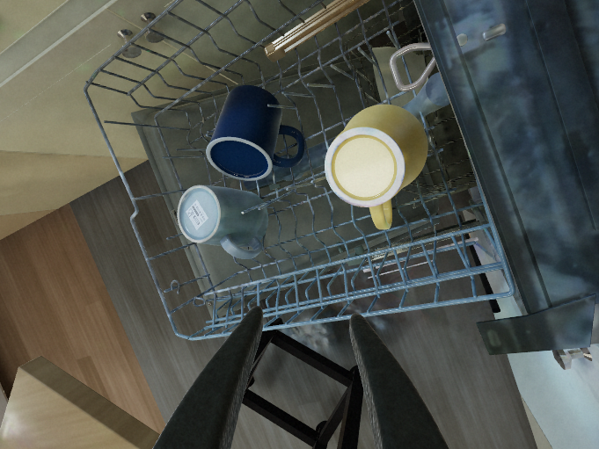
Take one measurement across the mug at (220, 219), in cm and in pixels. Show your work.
Actual span ~ 12.1 cm
Edge pixels: (177, 210), (266, 229)
Span in pixels = sqrt((266 - 177)**2 + (229 - 210)**2) = 91 px
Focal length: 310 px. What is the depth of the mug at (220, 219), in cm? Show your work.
Distance from the camera = focal length * actual span / span in pixels = 310 * 12.1 / 91 = 41.2 cm
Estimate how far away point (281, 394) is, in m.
1.207
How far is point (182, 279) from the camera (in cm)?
123.8
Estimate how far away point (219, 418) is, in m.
0.093
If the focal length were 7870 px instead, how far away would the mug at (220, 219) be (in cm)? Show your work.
Distance from the camera = focal length * actual span / span in pixels = 7870 * 12.1 / 91 = 1046.5 cm
